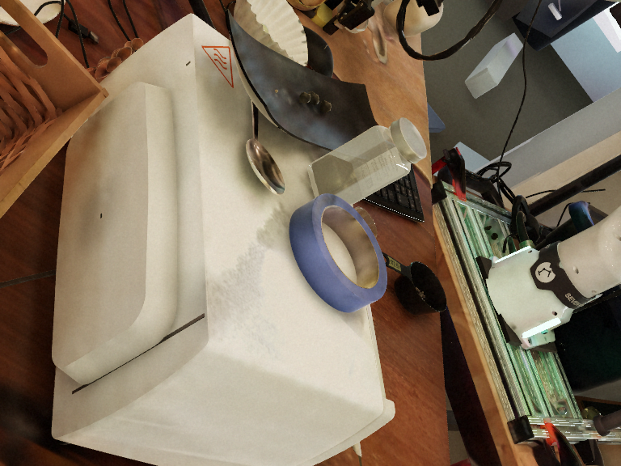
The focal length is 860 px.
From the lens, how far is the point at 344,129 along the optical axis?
0.900 meters

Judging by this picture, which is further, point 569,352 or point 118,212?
point 569,352

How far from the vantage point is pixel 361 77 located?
1565mm

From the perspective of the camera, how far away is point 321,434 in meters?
0.733

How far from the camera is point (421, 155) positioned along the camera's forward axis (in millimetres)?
778

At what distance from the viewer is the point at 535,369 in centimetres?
156.5

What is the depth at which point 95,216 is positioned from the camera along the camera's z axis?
2.371 feet

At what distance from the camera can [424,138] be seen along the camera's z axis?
1.665m

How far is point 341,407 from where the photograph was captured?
0.709m

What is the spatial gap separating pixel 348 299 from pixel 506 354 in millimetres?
834

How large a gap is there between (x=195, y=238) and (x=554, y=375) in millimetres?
1157

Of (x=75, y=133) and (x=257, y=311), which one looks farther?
(x=75, y=133)

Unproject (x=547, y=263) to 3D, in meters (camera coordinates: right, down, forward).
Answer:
(0.413, 0.053, 1.501)

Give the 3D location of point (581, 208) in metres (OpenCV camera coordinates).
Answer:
(0.528, -0.048, 1.678)

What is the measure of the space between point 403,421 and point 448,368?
42.2 centimetres

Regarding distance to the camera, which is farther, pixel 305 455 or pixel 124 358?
pixel 305 455

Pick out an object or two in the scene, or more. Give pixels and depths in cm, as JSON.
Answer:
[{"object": "clear container", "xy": [373, 172], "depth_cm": 77.9}, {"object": "black cup", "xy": [425, 274], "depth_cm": 133.3}, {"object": "black curved tray", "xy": [255, 60], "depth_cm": 78.6}, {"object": "blue tape roll", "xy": [348, 292], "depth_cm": 73.1}, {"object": "metal spoon", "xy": [268, 176], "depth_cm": 74.8}]

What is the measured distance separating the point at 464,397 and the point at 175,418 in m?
0.944
